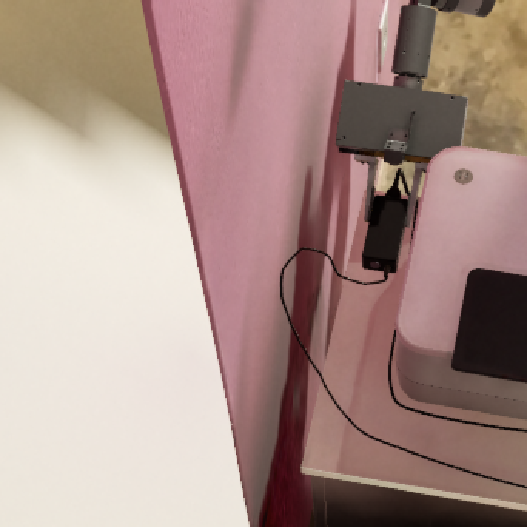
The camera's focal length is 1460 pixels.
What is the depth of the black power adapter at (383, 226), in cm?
180.6
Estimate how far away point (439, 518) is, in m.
1.784
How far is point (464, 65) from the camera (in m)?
2.950
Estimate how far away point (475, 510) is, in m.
1.745
